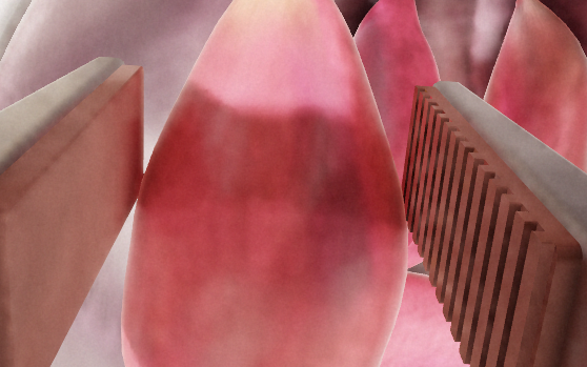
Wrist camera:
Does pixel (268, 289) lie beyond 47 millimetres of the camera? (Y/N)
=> Y.
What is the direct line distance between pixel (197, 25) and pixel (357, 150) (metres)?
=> Around 0.128 metres.
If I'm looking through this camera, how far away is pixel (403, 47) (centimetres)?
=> Around 22.0 centimetres.
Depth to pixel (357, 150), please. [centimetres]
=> Around 9.7 centimetres.
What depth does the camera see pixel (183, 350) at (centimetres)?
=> Around 9.5 centimetres.
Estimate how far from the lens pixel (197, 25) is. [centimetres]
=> Around 21.2 centimetres.
